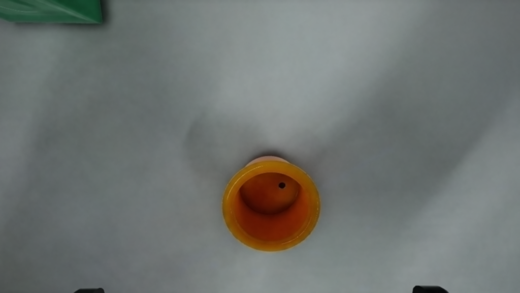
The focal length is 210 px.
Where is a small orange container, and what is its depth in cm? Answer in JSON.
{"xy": [266, 212], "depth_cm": 14.1}
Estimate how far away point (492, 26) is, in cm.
12.2
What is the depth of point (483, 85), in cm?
12.9
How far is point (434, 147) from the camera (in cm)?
13.7
